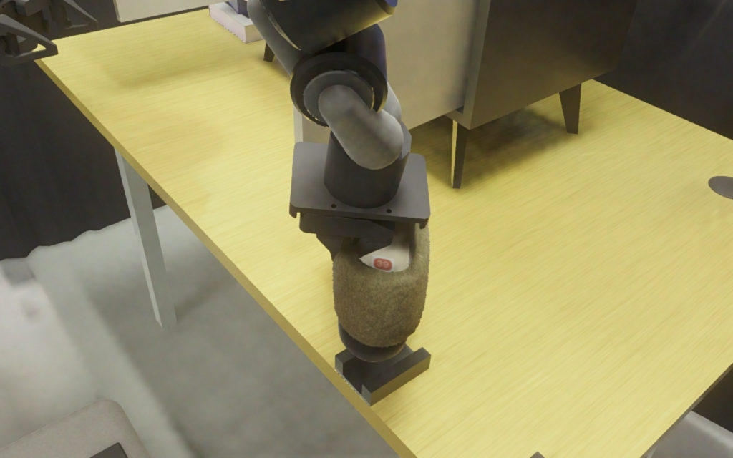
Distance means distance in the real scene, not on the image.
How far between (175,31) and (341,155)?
3.274ft

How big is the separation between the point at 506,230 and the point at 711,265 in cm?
25.0

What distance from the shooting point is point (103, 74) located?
110.9cm

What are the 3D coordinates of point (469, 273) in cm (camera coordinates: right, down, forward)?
(12.2, 5.2, 74.1)

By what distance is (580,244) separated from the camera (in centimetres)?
79.2

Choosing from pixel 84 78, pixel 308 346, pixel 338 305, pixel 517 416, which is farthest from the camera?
pixel 84 78

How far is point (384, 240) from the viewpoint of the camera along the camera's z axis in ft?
1.539

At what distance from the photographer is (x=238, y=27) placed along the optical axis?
4.086ft

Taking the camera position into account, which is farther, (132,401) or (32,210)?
(32,210)

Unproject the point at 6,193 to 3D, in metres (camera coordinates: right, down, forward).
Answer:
(-0.969, -0.095, 1.683)

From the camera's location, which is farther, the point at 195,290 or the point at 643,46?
the point at 195,290

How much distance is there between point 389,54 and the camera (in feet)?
2.149

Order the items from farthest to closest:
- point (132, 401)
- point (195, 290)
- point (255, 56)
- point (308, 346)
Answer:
1. point (195, 290)
2. point (132, 401)
3. point (255, 56)
4. point (308, 346)

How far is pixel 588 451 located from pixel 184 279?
1404 millimetres

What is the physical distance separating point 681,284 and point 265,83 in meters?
0.736

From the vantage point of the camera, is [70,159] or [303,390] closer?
[303,390]

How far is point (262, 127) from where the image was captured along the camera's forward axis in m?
0.985

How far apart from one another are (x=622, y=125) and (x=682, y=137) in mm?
94

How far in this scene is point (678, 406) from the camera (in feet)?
1.984

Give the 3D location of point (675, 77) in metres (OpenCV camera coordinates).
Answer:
(0.535, -0.262, 1.085)

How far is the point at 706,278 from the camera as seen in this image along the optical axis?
752mm

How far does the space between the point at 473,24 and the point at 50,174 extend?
1407 millimetres

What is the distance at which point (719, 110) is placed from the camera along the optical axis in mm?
1056
